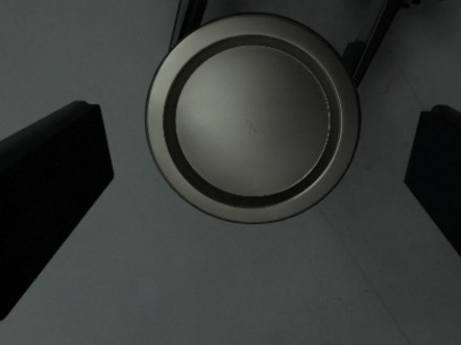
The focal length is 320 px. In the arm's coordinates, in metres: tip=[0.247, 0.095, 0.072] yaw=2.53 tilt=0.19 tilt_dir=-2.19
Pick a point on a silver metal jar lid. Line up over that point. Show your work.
Silver metal jar lid: pixel (270, 88)
Where the gripper would land: (256, 124)
Offset right in the picture: about 0.004 m
Offset up in the picture: about 0.011 m
Picture right, in the arm's axes = (cos(yaw), sin(yaw)) = (cos(2.53), sin(2.53)) = (-0.819, 0.574)
Picture up, in the arm's axes = (-sin(yaw), cos(yaw)) = (-0.574, -0.819)
Move = offset right * picture right + offset up * picture up = 0.004 * (-0.819, 0.574) + 0.011 * (-0.574, -0.819) = (-0.010, -0.007) m
New position = tip + move = (0.247, 0.095) + (-0.010, -0.007) = (0.237, 0.088) m
Distance to move = sqrt((-0.010)^2 + (-0.007)^2) = 0.012 m
Lined up before moving (within 0.02 m)? 0.012 < 0.02, so yes
